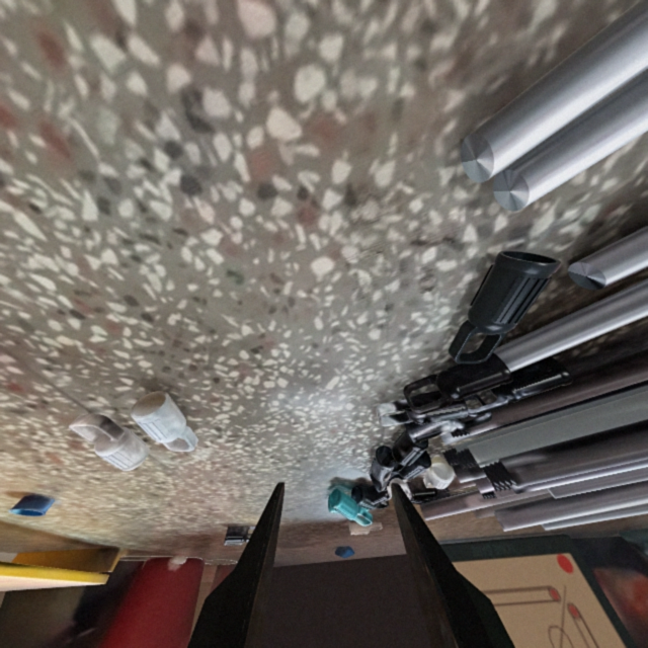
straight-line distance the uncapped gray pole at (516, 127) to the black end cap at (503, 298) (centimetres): 8.0
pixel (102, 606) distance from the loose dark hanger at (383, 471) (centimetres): 125.8
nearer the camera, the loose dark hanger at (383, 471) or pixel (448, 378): pixel (448, 378)
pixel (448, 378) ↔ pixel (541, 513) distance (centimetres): 28.5
